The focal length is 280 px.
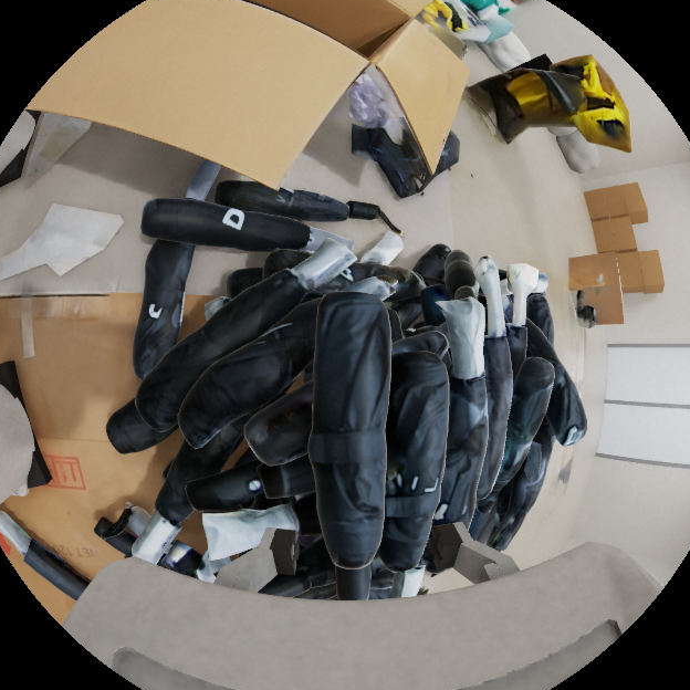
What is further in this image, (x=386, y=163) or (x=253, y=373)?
(x=386, y=163)

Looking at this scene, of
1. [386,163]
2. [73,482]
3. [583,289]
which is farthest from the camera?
[583,289]

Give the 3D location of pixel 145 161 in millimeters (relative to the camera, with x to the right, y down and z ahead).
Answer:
(-299, -274, 270)

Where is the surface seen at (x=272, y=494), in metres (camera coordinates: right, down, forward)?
(-0.062, 0.128, 0.207)

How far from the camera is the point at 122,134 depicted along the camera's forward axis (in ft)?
0.783

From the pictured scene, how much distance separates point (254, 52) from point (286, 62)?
0.033 meters

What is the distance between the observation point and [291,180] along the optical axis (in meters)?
0.397

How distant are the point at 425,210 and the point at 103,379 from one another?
680mm

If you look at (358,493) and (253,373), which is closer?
(358,493)

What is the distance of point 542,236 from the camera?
1.041 metres

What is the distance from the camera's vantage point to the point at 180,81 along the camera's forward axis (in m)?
0.126

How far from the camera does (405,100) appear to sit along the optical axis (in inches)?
9.17

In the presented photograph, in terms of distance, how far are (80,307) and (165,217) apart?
0.177m

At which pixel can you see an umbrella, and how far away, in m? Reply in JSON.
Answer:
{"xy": [205, 342], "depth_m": 0.235}

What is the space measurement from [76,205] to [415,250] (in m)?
0.617

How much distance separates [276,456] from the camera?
18.8cm

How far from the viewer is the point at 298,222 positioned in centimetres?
34.7

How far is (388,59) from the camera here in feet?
0.632
